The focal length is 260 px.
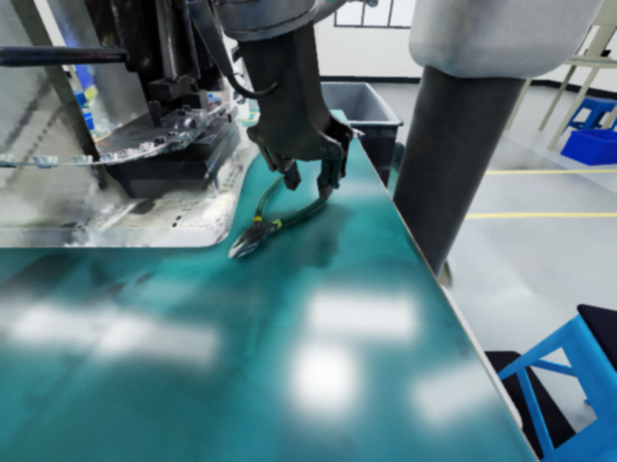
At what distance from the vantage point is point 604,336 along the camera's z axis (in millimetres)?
592

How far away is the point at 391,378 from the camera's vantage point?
6.10 inches

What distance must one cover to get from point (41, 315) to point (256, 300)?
0.148 meters

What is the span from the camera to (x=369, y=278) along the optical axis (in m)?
0.218

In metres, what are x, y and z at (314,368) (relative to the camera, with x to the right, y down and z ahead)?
(0.004, 0.083, 0.159)

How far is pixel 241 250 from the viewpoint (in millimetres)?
230

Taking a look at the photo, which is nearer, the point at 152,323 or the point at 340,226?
the point at 152,323

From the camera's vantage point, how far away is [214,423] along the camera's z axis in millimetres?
136

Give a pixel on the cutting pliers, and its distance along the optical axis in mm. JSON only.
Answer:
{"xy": [254, 240], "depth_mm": 242}

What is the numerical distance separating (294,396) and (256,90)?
0.199 m

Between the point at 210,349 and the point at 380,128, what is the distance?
72.9 centimetres

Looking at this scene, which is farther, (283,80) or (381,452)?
(283,80)

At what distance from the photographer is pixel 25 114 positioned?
0.647 feet

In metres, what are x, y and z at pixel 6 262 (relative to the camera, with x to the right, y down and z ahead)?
(-0.258, 0.027, 0.225)

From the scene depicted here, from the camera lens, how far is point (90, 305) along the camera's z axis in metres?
0.192

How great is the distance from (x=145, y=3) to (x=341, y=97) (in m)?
1.145

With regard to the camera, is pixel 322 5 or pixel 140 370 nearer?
pixel 140 370

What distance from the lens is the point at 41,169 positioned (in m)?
0.222
